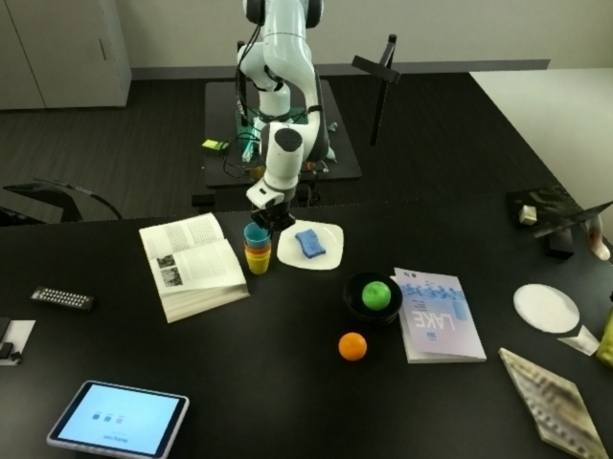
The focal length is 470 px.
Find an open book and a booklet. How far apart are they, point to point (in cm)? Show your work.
Open book: at (180, 270), depth: about 135.3 cm
Booklet: at (427, 310), depth: about 135.1 cm
Gap in the image plane: about 72.6 cm
Depth gap = 135.3 - 135.1 = 0.2 cm
Straight-line distance = sqrt(gap in the image plane^2 + depth gap^2) = sqrt(72.6^2 + 0.2^2) = 72.6 cm
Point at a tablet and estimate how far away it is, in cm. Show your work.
Location: (147, 428)
Opposite edges: (64, 412), (178, 431)
Size in pixels = sqrt((178 - 64)^2 + (431 - 412)^2) = 116 px
True size: about 26.6 cm
Depth = focal length * true size / size in pixels = 470 * 26.6 / 116 = 107.8 cm
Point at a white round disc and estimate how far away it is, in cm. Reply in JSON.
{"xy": [542, 300], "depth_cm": 143.5}
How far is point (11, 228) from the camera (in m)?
1.536
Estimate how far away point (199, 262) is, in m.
1.380
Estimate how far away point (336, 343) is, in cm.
129.7
